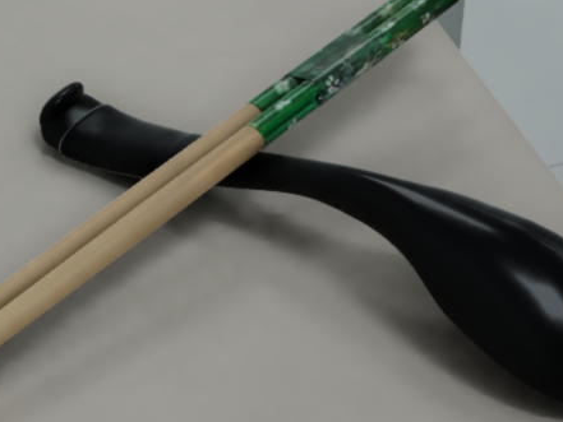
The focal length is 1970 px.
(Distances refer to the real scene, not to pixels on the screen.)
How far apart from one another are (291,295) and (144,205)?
4.0 cm

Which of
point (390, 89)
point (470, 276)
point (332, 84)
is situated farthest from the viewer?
point (390, 89)

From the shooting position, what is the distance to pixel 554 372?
417 mm

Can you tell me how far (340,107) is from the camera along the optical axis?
0.506 meters

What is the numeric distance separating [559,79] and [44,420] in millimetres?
1491

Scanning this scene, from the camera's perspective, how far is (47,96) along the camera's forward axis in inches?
19.95

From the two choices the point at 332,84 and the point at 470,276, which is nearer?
the point at 470,276

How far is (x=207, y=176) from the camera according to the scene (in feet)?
1.468

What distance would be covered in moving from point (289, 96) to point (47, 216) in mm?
64

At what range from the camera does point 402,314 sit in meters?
0.447

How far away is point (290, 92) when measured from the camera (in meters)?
0.466

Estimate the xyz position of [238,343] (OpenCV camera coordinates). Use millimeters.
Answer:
(-10, 29, 438)

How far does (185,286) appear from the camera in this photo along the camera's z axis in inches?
17.81

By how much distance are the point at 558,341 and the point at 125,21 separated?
17.3cm

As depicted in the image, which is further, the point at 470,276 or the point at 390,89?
the point at 390,89

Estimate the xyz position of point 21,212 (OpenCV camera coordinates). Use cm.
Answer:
(-6.2, 0.0, 47.1)

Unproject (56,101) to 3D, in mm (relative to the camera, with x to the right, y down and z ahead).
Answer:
(-55, -27, 484)

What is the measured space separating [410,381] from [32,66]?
147 millimetres

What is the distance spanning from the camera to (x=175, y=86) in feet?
1.677

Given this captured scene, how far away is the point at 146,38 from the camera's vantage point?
0.527 meters

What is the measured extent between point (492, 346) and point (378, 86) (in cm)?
11.2

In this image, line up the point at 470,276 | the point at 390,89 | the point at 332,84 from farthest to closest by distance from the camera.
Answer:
the point at 390,89, the point at 332,84, the point at 470,276

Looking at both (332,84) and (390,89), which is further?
(390,89)
